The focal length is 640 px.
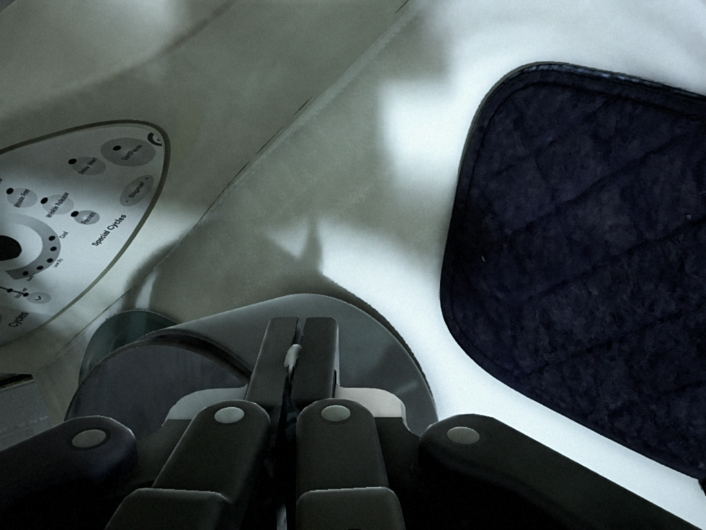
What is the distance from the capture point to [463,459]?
0.275ft

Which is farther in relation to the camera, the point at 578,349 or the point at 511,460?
the point at 578,349

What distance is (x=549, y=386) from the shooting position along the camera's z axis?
335mm

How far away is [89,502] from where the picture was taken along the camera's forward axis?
85mm

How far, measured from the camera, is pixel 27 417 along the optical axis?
172.5 centimetres

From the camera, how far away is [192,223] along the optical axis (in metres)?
0.50

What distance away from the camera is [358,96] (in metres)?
0.39

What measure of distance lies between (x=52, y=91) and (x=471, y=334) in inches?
10.93

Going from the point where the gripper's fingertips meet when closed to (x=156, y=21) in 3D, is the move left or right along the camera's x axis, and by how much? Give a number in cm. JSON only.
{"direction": "left", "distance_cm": 9.8}

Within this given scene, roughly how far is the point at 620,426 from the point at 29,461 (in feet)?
0.97

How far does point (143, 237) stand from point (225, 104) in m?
0.15

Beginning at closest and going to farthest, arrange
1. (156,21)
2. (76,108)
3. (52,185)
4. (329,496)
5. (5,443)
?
(329,496), (156,21), (76,108), (52,185), (5,443)

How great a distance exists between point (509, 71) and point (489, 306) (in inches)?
4.88

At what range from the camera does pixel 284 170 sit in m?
0.43

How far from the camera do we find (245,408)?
9.7cm

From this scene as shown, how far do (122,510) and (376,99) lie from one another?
341mm

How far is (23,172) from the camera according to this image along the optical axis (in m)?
0.42

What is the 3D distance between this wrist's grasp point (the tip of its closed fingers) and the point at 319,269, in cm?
29.1

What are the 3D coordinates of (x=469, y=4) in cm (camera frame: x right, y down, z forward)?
(6.2, -13.8, 34.1)

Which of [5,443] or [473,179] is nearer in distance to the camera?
[473,179]

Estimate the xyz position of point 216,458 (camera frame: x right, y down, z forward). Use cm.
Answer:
(-1.8, 2.6, 8.5)

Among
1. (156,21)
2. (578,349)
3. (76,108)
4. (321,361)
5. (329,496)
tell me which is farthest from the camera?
(76,108)

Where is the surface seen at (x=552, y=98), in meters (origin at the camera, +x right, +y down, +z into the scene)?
(0.097, -0.081, 0.310)

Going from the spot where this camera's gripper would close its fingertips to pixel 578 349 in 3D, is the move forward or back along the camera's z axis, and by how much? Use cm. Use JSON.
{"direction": "forward", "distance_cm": 18.3}

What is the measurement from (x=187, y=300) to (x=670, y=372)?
35.7 cm

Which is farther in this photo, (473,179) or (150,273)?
(150,273)

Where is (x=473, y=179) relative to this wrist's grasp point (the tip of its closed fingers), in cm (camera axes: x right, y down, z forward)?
(7.5, -6.6, 20.3)
